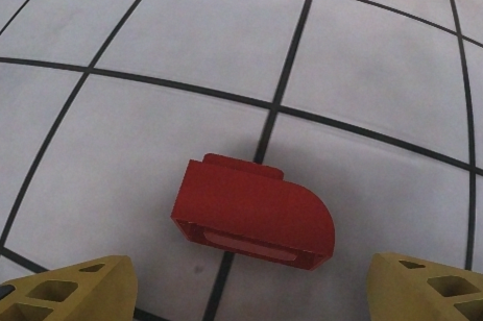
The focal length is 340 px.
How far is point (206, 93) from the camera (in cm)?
15.0
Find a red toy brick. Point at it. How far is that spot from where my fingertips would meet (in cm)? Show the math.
Where the fingertips would meet: at (249, 270), depth ≈ 9.6 cm
Red toy brick: at (282, 230), depth ≈ 9.5 cm
Forward = object depth - fingertip depth = 9.5 - 9.6 = -0.1 cm
Right of the fingertips ≈ 0.9 cm
Down from the fingertips ≈ -1.2 cm
Total distance = √(forward² + right² + down²) = √((-0.1)² + 0.9² + (-1.2)²) = 1.5 cm
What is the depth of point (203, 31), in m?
0.165
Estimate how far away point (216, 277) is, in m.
0.121
